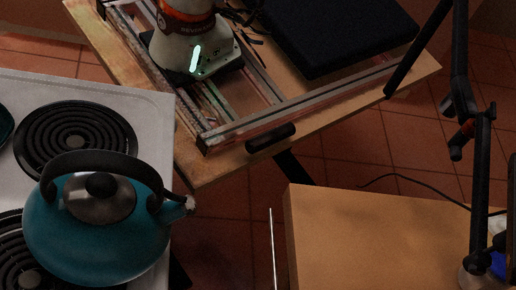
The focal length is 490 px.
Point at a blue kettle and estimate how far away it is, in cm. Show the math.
Pixel: (87, 242)
Endpoints: (40, 175), (157, 260)
Span in the image = sqrt((157 - 40)^2 + (260 - 175)^2) = 145 px
Physical span: about 19.4 cm
Depth = focal length * physical span / span in the image = 490 * 19.4 / 145 = 65.6 cm
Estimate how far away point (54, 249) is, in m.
0.646
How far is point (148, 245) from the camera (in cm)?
69.4
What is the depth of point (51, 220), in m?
0.647
